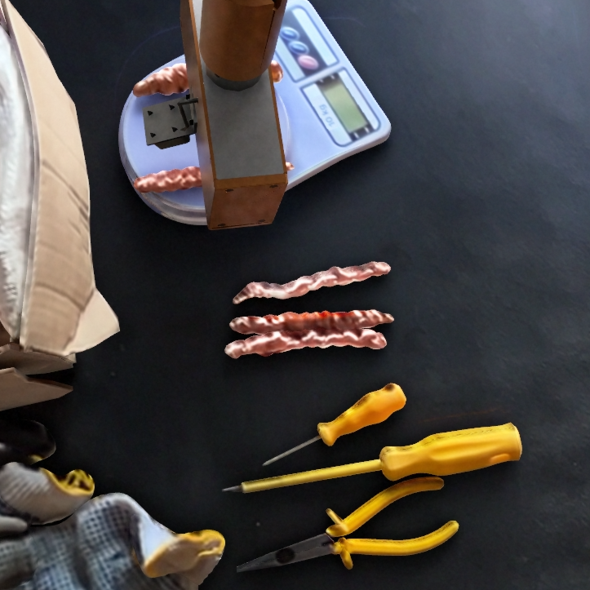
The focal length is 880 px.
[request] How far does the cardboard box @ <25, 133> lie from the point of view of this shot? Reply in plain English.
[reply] The distance between the lens and the cardboard box @ <25, 133> is 575 mm.
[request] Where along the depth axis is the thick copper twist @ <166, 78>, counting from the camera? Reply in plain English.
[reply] The camera sees the thick copper twist @ <166, 78> at a depth of 716 mm.
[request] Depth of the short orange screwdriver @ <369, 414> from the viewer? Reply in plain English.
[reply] The distance from the camera to the short orange screwdriver @ <369, 414> is 703 mm.
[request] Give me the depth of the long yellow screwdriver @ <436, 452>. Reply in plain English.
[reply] The z-distance from the camera to the long yellow screwdriver @ <436, 452> is 691 mm.
